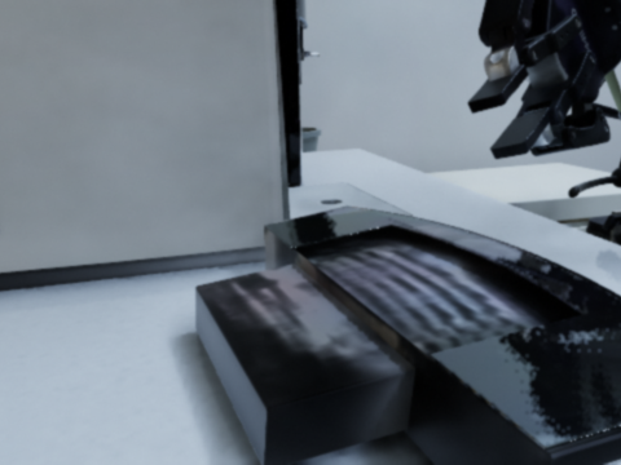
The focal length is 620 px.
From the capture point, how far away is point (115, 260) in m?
0.42

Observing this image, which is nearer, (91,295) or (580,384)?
(580,384)

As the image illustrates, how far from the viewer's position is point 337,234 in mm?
357

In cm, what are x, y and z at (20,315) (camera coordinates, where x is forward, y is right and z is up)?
(36.9, -17.5, -5.0)

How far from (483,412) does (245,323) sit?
0.405ft

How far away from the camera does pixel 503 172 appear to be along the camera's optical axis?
159.8cm

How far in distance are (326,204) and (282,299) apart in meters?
0.25

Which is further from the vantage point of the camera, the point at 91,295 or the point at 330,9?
the point at 330,9

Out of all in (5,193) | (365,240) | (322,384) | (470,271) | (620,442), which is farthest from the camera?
(5,193)

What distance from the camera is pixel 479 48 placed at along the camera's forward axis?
160.8 cm

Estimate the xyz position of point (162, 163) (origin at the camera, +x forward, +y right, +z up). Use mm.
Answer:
(416, -100, 47)

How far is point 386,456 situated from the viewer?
0.22m

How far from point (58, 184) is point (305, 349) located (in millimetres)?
244

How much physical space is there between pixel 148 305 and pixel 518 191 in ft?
3.66

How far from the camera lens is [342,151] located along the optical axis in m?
1.10

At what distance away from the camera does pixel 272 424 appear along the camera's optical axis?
205 mm

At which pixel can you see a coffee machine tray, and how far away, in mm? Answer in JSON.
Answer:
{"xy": [522, 384], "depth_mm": 181}

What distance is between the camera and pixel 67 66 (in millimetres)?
389
